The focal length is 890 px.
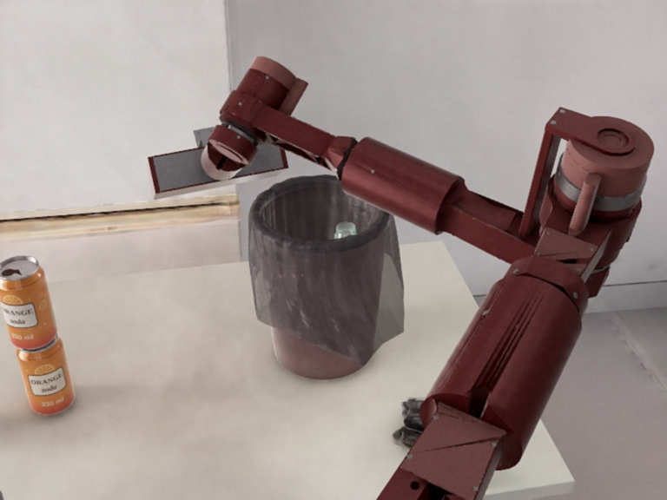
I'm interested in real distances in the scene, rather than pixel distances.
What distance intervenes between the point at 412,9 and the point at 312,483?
1346mm

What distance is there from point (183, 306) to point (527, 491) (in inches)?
25.20

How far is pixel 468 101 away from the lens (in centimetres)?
230.1

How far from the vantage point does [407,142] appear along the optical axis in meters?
2.345

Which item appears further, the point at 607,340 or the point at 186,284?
the point at 607,340

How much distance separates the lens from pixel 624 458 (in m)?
2.224

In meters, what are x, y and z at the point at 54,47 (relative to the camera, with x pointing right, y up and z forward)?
(-0.457, 0.332, 1.455)

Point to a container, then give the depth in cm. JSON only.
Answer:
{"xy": [341, 299], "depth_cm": 119.1}

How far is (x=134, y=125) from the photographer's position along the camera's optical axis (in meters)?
1.554

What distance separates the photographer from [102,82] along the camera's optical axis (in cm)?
150.2

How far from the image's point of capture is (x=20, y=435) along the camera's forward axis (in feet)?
4.077

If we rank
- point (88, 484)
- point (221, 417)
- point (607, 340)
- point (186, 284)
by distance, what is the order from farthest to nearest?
point (607, 340) > point (186, 284) > point (221, 417) > point (88, 484)

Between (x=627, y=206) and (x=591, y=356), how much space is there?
76.80 inches

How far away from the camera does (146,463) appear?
3.927ft

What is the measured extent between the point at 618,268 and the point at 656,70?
0.623m

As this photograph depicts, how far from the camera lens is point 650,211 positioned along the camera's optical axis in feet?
8.378

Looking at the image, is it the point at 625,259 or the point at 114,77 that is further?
the point at 625,259

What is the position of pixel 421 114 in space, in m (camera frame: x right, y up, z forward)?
(0.229, 0.352, 2.305)
